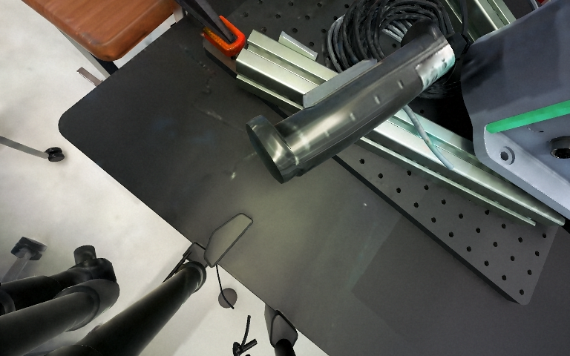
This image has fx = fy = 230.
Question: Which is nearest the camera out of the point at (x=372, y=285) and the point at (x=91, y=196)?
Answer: point at (x=372, y=285)

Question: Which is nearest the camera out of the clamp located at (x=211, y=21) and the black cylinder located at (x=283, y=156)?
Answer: black cylinder

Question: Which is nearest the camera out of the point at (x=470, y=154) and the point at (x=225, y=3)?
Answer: point at (x=470, y=154)

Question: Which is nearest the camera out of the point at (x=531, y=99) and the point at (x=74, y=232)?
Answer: point at (x=531, y=99)

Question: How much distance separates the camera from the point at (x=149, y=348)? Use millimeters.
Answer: 861

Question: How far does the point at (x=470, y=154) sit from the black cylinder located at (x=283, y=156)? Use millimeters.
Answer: 195

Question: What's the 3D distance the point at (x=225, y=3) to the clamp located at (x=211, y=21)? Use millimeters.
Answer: 67

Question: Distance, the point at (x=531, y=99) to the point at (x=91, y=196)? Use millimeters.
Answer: 1229

